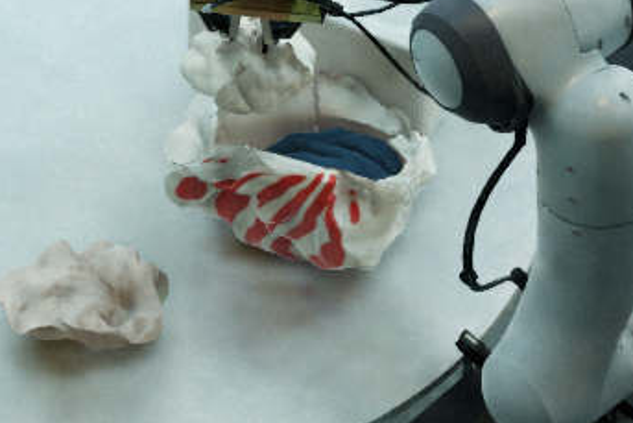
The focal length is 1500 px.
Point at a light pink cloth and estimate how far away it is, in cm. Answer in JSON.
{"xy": [126, 303], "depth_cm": 178.2}
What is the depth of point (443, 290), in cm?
187.9
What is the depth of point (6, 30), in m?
2.082
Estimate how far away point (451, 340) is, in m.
1.833
